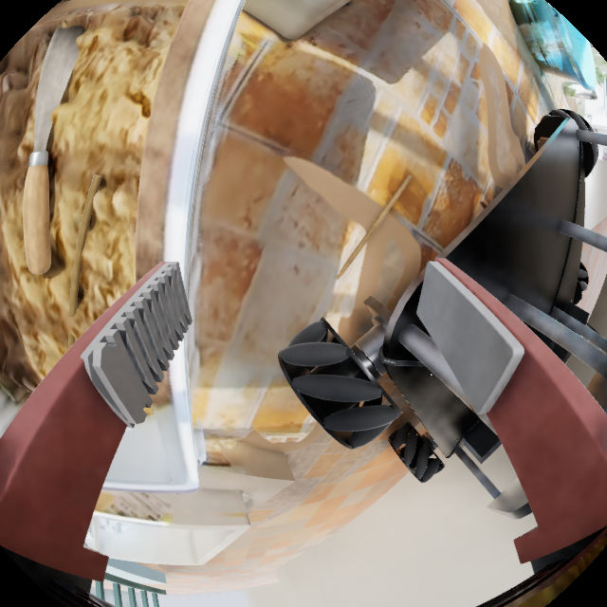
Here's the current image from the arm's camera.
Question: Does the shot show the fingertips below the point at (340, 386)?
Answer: No.

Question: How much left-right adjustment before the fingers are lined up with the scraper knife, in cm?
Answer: Around 17.2 centimeters to the left.

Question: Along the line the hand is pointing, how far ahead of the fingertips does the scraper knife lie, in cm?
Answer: Looks like 6.0 centimeters.

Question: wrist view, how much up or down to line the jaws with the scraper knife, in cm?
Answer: 3.2 centimeters up in the tool frame.

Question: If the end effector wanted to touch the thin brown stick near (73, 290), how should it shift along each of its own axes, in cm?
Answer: Using the gripper's own axes, the move from the fingertips to the thin brown stick near (73, 290) is 16.8 centimeters to the left, 3.2 centimeters down and 6.8 centimeters forward.

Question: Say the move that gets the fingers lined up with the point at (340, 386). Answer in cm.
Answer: You'd go 3.4 centimeters to the right and 14.0 centimeters down.

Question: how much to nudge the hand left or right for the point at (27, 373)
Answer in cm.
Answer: Around 26.4 centimeters to the left.

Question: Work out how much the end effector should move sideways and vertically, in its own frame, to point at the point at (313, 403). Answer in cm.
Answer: To line the gripper up with the point at (313, 403) in its own frame, it should move 1.1 centimeters to the right and 17.3 centimeters down.

